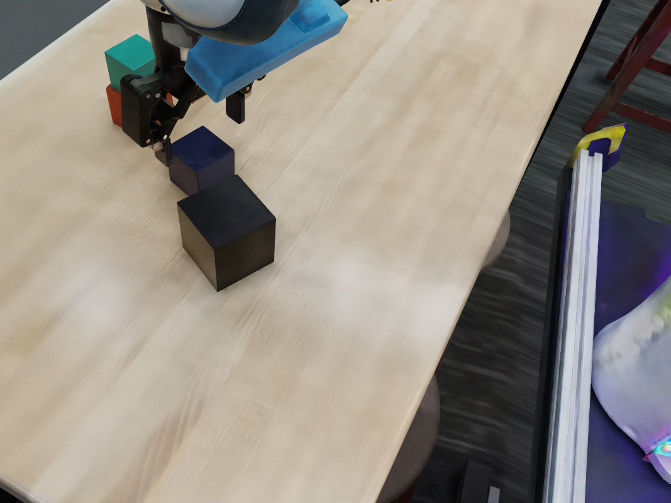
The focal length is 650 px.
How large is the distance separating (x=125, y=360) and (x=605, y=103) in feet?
7.023

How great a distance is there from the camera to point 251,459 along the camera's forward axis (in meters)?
0.519

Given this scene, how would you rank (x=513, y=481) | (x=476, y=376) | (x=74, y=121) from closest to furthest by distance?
(x=74, y=121)
(x=513, y=481)
(x=476, y=376)

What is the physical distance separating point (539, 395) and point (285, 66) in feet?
1.641

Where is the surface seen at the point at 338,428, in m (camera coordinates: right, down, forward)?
(0.002, 0.149, 0.543)

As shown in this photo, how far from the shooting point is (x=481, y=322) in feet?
5.976

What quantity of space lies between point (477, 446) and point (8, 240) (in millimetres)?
1284

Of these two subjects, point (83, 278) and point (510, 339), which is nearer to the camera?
point (83, 278)

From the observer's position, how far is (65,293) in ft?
1.939

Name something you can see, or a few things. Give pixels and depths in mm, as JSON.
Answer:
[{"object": "black block", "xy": [216, 243], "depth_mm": 560}, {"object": "stool", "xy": [635, 57], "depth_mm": 2140}]

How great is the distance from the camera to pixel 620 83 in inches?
87.10

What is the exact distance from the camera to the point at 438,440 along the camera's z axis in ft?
5.240

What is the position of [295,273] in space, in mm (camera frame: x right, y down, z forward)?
(-39, 22, 633)

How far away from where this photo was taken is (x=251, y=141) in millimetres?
736

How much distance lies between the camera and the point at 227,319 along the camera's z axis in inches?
23.38

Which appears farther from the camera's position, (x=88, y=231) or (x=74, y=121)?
(x=74, y=121)

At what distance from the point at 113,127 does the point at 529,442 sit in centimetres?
131.2

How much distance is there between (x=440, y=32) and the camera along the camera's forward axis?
0.906 meters
